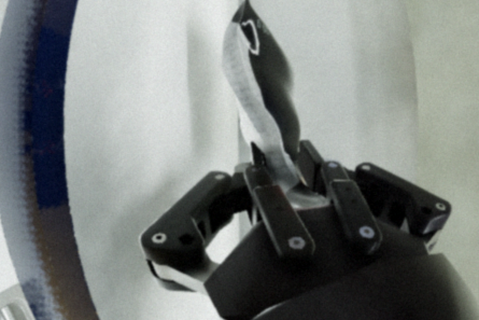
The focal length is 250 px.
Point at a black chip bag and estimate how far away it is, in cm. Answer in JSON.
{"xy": [255, 61], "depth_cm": 14.7}
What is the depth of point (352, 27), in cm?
36.7
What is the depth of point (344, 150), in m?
0.37
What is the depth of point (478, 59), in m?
0.19
